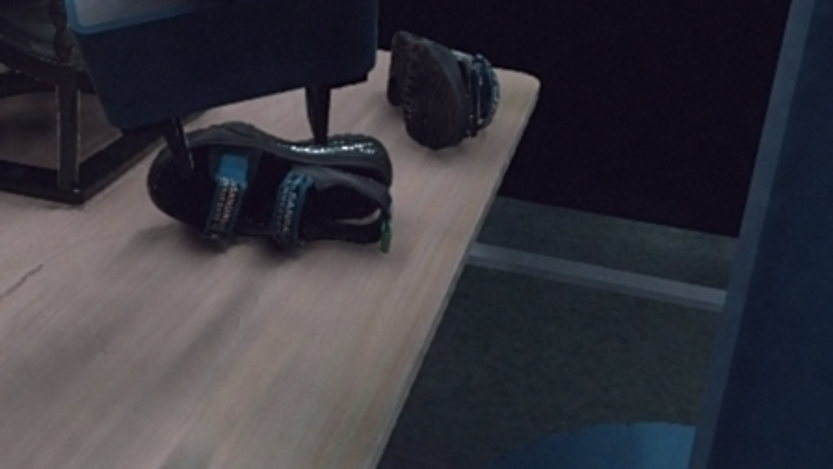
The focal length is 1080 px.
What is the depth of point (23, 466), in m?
0.538
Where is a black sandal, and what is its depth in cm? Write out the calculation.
Pixel: (346, 181)
Opposite edges: (149, 173), (392, 196)
Span in pixels = √((392 - 149)² + (196 - 173)²) = 244 px
Real span ≈ 17.1 cm
Depth = focal length × real span / span in pixels = 1080 × 17.1 / 244 = 75.7 cm
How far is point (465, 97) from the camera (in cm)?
92.8
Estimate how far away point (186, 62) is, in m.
0.514
